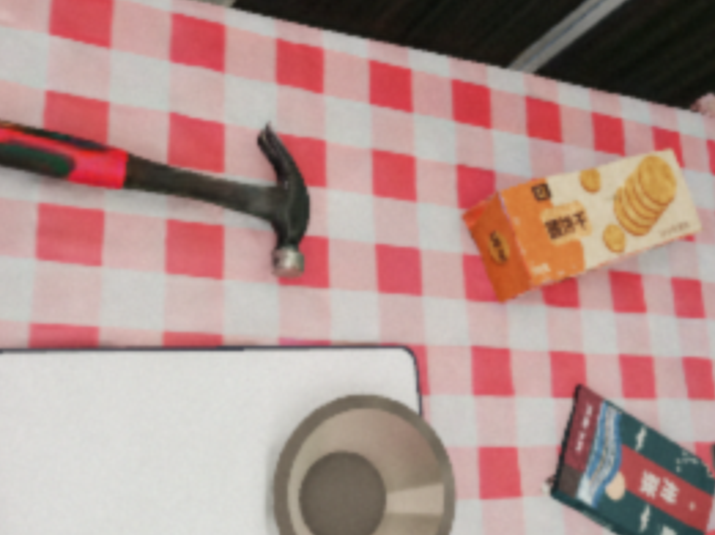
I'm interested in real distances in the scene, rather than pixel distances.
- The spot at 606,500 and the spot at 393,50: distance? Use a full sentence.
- The distance from the spot at 606,500 to the spot at 393,50 is 17.0 inches.
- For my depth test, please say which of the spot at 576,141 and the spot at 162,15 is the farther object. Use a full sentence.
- Between the spot at 576,141 and the spot at 162,15, the more distant from the lens is the spot at 576,141.
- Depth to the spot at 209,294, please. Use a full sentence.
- The spot at 209,294 is at a depth of 26.2 inches.
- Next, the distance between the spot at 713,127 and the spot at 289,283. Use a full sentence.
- The distance separating the spot at 713,127 and the spot at 289,283 is roughly 21.4 inches.
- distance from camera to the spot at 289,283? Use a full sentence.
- The distance between the lens and the spot at 289,283 is 27.4 inches.
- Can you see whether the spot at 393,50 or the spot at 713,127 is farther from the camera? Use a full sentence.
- Given the spot at 393,50 and the spot at 713,127, the farther one from the lens is the spot at 713,127.
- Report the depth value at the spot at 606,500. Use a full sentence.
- Looking through the camera, the spot at 606,500 is about 29.5 inches away.
